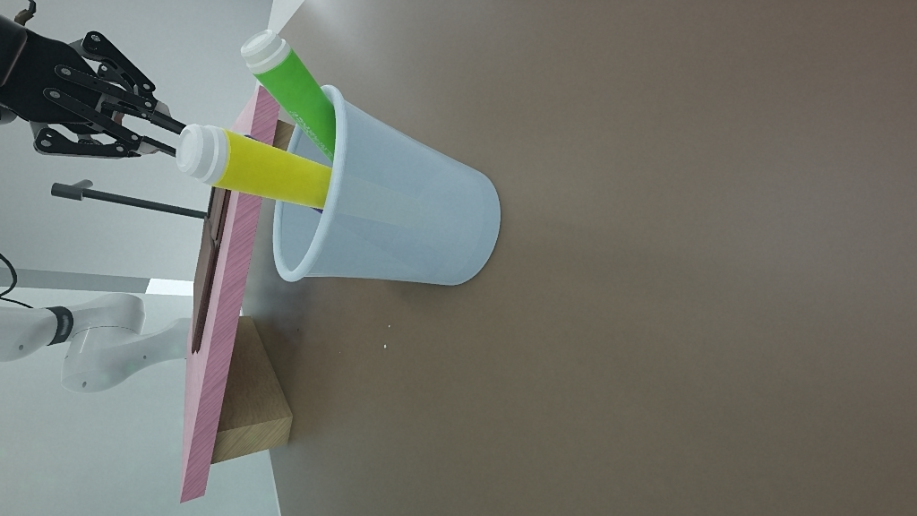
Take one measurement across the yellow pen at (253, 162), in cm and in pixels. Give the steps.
True size ~ 1.6 cm
Endpoints: (246, 193), (259, 141)
Apparent size = sqrt((259 - 246)**2 + (193 - 141)**2) = 54 px
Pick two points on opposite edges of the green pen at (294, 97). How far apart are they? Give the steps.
True size ~ 1.6 cm
Endpoints: (283, 108), (315, 80)
Apparent size = sqrt((315 - 283)**2 + (108 - 80)**2) = 43 px
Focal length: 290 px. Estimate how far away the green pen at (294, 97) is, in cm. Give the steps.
Distance = focal length * true size / apparent size = 290 * 1.6 / 43 = 10.8 cm
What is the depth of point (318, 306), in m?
0.38
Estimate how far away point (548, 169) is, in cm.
15.9
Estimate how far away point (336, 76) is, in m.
0.46
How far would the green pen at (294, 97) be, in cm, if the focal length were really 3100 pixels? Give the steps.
Distance = focal length * true size / apparent size = 3100 * 1.6 / 43 = 115.3 cm
